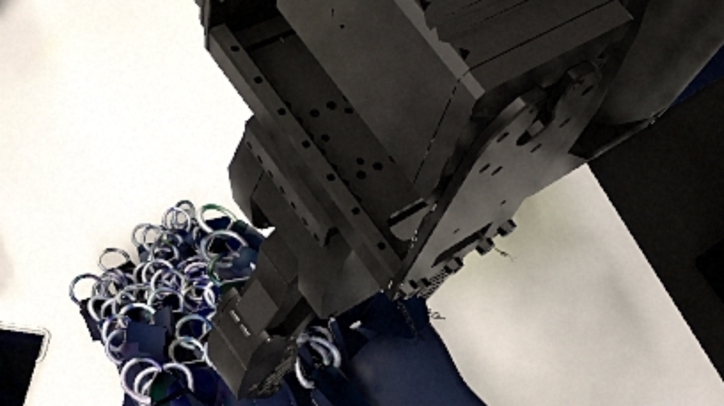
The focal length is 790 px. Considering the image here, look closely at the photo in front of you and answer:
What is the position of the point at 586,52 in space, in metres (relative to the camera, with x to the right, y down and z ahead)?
(0.044, -0.029, 0.151)

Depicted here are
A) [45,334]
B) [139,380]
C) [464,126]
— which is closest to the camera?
[464,126]

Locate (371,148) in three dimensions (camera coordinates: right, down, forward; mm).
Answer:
(3, -16, 236)

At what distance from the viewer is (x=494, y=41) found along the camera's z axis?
0.471ft

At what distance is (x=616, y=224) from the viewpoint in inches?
25.13

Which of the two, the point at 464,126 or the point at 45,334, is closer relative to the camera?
the point at 464,126

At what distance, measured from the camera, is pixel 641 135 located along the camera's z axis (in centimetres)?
116.0

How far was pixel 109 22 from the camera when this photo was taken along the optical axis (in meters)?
0.684

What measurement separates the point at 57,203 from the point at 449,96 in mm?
534

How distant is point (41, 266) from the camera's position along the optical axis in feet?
1.976

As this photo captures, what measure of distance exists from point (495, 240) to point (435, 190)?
0.470 m

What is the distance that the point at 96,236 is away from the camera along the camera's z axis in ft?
2.011

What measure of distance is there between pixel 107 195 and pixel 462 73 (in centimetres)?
52.9

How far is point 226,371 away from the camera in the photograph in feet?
1.087

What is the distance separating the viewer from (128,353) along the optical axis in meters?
0.461

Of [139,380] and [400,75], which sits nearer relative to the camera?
[400,75]

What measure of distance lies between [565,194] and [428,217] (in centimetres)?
49.2

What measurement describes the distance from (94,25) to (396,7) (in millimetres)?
588

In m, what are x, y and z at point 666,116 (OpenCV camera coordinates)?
(0.468, -0.135, 1.177)

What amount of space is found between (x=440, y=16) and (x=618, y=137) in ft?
0.399

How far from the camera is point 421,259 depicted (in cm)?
19.7

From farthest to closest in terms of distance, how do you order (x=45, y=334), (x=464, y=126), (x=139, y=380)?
(x=45, y=334)
(x=139, y=380)
(x=464, y=126)
